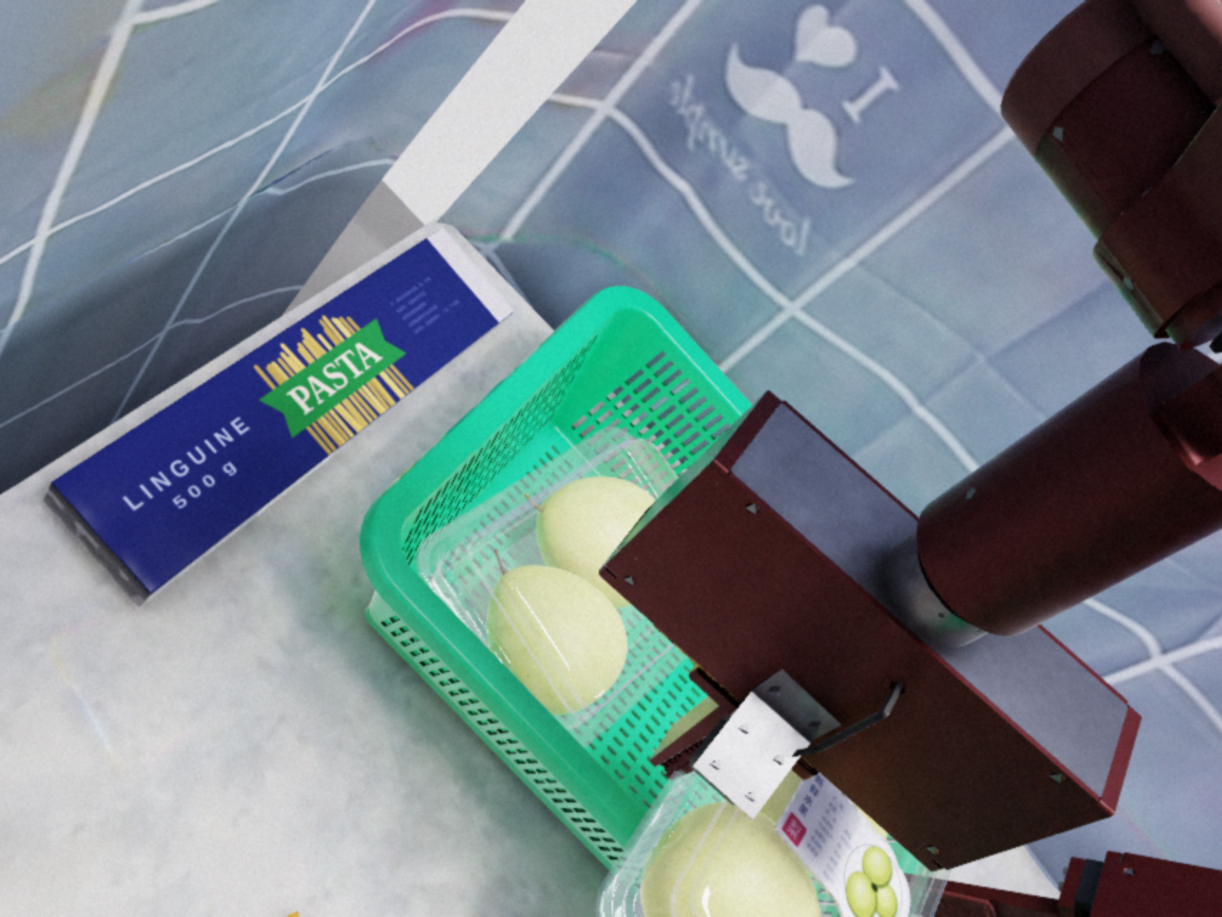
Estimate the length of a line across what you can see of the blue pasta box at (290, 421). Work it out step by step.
True span ~ 6.9 cm
Edges: (241, 358), (323, 463)
Span in the image = sqrt((323 - 241)**2 + (463 - 358)**2) = 133 px
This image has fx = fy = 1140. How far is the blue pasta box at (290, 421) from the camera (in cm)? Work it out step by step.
Depth = focal length * true span / span in the image = 1140 * 6.9 / 133 = 59.1 cm
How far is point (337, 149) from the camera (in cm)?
70.3
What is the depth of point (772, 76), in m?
0.577
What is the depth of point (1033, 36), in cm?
49.4
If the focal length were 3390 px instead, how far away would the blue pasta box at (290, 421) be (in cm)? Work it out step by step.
Depth = focal length * true span / span in the image = 3390 * 6.9 / 133 = 175.9 cm
